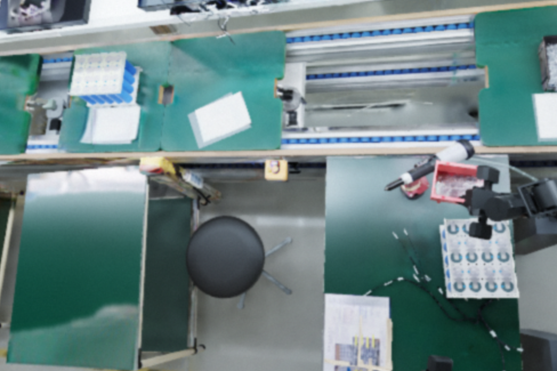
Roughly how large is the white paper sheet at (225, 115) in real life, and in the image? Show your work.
Actual size ≈ 23.2 cm
Edges: (193, 129), (246, 107)
Size in the image = √((246 − 193)² + (129 − 107)²) = 57 px
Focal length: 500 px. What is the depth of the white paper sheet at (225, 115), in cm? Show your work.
Depth = focal length × actual size ÷ size in the image = 500 × 23.2 ÷ 57 = 203.5 cm
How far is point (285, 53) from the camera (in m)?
1.987
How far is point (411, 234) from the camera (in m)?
1.685
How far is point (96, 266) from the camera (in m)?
2.009
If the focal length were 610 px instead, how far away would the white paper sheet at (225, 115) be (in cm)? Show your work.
Depth = focal length × actual size ÷ size in the image = 610 × 23.2 ÷ 57 = 248.3 cm
